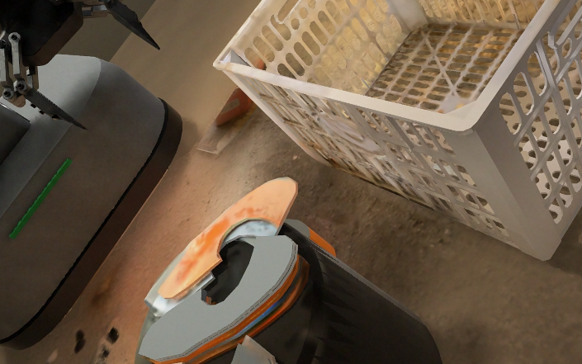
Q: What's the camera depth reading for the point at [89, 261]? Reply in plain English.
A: The distance between the lens and the point at [89, 261] is 35 in.
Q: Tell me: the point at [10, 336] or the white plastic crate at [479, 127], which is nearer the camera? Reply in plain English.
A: Looking at the point at [10, 336] and the white plastic crate at [479, 127], what sits nearer the lens is the white plastic crate at [479, 127].
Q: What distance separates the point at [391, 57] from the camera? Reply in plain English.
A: The distance from the camera to the point at [391, 57] is 31 in.
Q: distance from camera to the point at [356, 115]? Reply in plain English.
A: The camera sees the point at [356, 115] at a depth of 18 in.
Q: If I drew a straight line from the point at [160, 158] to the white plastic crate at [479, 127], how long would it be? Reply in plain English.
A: Straight-line distance, the point at [160, 158] to the white plastic crate at [479, 127]: 29 in.
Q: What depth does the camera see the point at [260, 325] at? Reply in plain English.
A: From where the picture was taken, the point at [260, 325] is about 14 in away.
